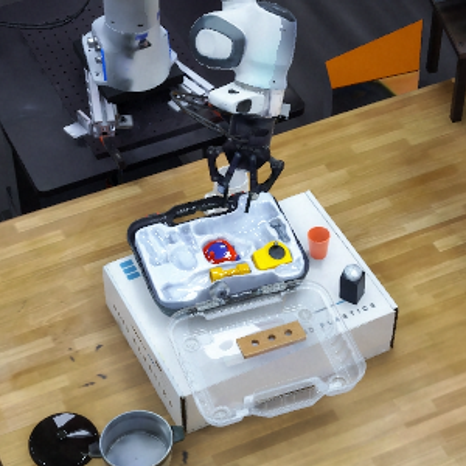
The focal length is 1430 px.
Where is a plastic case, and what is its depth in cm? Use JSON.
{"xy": [207, 370], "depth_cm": 239.9}
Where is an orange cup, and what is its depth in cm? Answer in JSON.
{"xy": [323, 233], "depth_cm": 255.6}
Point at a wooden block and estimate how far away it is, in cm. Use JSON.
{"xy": [267, 334], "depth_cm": 243.3}
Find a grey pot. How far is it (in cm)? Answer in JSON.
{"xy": [139, 455], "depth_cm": 242.4}
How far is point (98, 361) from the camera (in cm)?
256.6
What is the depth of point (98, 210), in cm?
281.9
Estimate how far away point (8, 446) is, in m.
2.446
